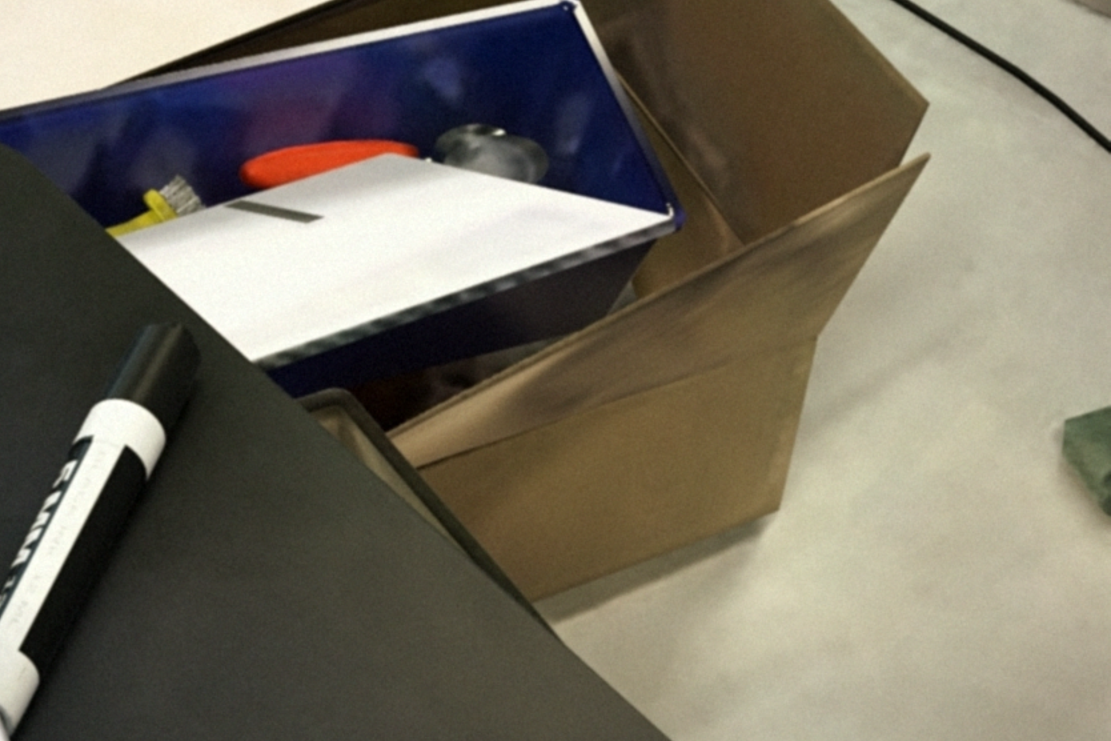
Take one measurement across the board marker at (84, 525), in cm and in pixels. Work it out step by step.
Real span ~ 1.7 cm
Opposite edges: (44, 505), (113, 540)
Span in pixels = sqrt((113 - 44)**2 + (540 - 505)**2) = 77 px
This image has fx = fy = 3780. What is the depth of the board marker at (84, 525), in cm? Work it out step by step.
Distance from the camera = focal length * real span / span in pixels = 3780 * 1.7 / 77 = 83.5 cm
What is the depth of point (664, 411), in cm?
174.8
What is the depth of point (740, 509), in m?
1.84
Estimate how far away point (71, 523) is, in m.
0.81
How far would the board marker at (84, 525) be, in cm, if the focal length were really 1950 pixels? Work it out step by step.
Distance from the camera = focal length * real span / span in pixels = 1950 * 1.7 / 77 = 43.1 cm
